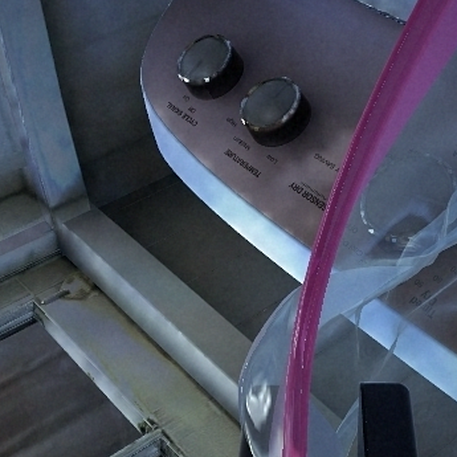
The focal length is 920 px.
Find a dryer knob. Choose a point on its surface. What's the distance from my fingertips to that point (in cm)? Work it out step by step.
Where the fingertips would meet: pixel (330, 434), depth ≈ 13.2 cm
Dryer knob: pixel (272, 122), depth ≈ 68.4 cm
Ahead = object depth - fingertip depth = 68.4 - 13.2 = 55.2 cm
Right of the fingertips ≈ -4.1 cm
Down from the fingertips ≈ -11.2 cm
Total distance = sqrt(ahead^2 + right^2 + down^2) = sqrt(55.2^2 + (-4.1)^2 + (-11.2)^2) = 56.5 cm
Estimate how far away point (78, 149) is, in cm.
102.8
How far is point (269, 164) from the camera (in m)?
0.69
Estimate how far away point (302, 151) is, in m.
0.69
